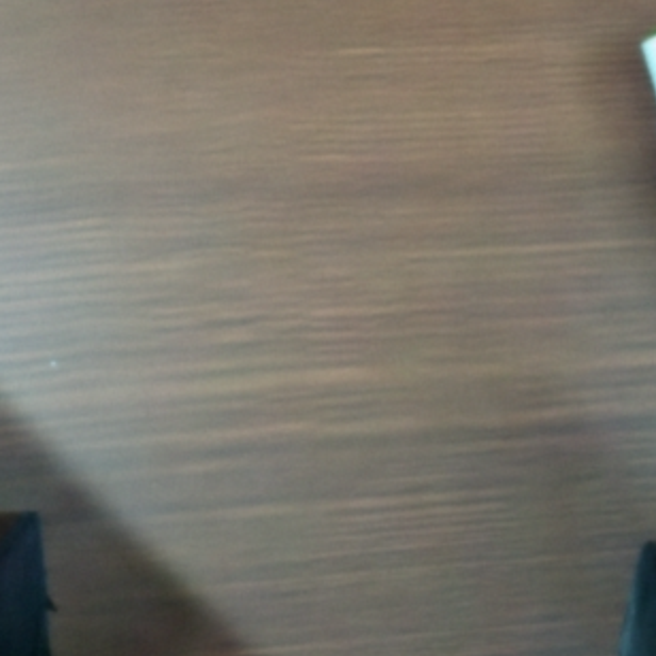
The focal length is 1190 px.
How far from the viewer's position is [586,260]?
0.887 ft

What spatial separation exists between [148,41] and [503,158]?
8.4 cm

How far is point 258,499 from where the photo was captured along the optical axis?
26.5 centimetres

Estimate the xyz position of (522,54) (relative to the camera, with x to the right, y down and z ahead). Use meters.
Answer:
(0.044, -0.062, 0.268)

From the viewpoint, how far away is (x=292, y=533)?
266 millimetres

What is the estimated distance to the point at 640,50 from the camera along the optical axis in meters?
0.270

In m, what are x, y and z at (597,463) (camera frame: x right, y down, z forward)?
(0.061, 0.031, 0.272)

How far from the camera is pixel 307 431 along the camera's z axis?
0.266 meters

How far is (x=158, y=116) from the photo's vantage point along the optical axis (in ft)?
0.855

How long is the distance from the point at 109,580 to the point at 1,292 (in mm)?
67

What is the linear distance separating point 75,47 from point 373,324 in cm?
9.0

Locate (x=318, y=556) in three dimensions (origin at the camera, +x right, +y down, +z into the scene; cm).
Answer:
(-0.2, 5.1, 26.7)

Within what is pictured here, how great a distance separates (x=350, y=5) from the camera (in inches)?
10.38

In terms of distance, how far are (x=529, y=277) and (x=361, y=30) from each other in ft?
0.222

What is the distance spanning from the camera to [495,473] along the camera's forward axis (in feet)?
0.885

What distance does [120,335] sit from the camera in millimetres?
261

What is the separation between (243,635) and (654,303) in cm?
11.9
